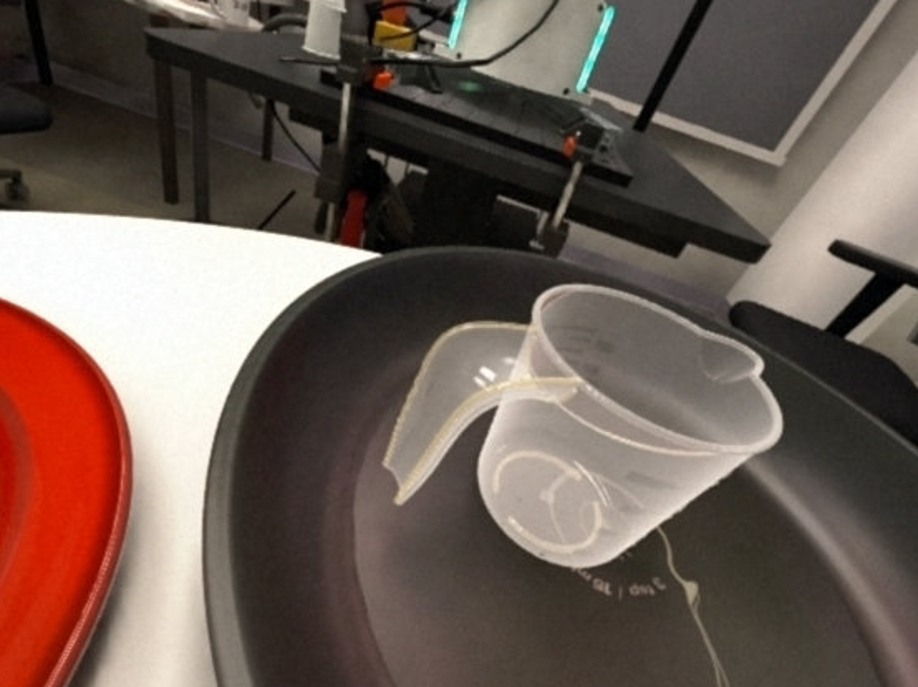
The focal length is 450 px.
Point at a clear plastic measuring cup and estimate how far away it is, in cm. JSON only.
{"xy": [620, 398], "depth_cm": 20.2}
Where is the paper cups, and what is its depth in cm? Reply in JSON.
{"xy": [320, 32], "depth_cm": 52.2}
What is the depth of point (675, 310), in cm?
28.6
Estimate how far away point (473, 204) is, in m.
0.494
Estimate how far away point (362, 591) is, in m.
0.151
